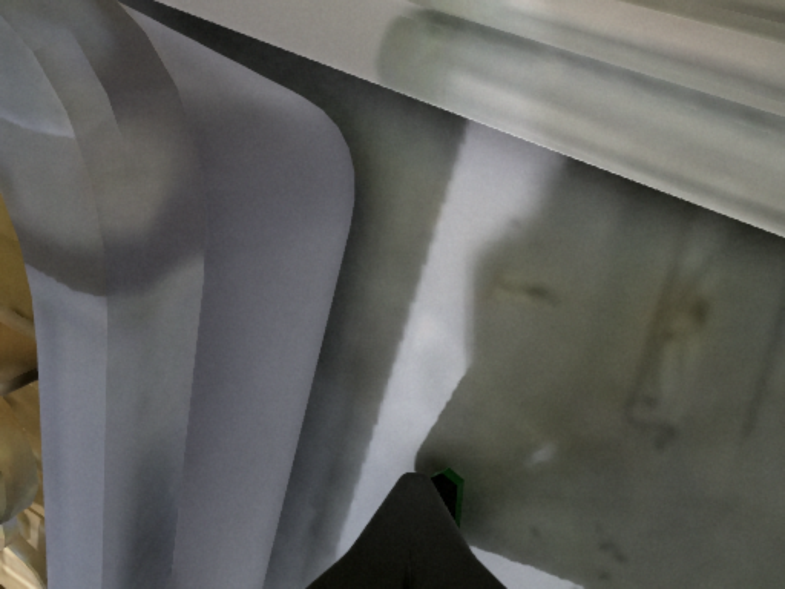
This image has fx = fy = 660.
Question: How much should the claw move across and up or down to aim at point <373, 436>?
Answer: 0.8 centimeters left, then 0.9 centimeters up

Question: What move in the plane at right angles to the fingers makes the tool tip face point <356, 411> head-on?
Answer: 1.1 centimeters left, then 1.3 centimeters up

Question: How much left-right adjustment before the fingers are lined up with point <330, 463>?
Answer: 1.6 centimeters left

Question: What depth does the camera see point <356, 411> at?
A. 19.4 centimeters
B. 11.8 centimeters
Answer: B

